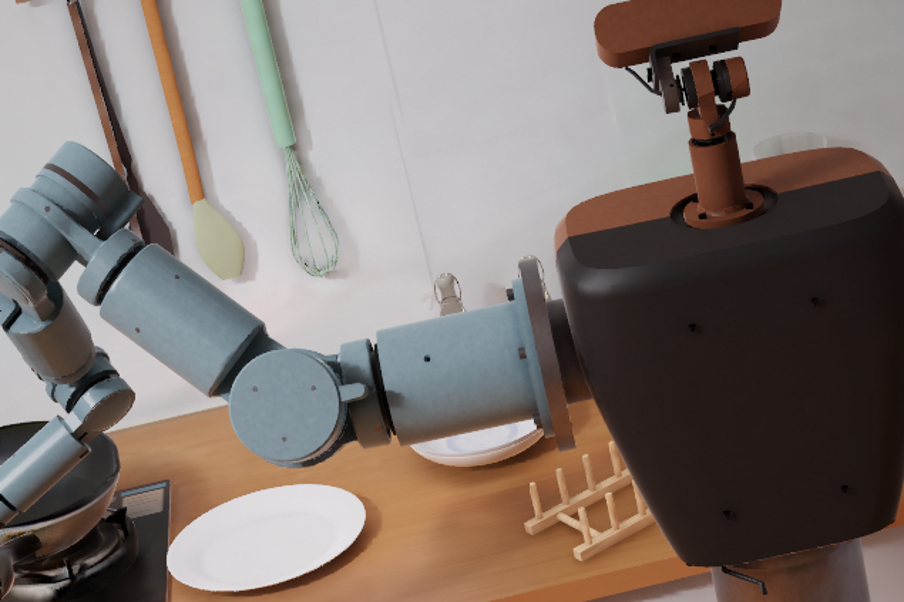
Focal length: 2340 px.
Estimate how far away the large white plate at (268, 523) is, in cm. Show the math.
Actual size ≈ 25.3 cm
Edge pixels: (169, 570), (362, 505)
Size in pixels = √((362 - 169)² + (570 - 505)²) = 204 px
Depth = focal length × actual size / size in pixels = 2340 × 25.3 / 204 = 290.2 cm
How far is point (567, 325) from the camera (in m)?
1.958
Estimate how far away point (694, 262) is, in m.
1.873
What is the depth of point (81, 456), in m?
2.252
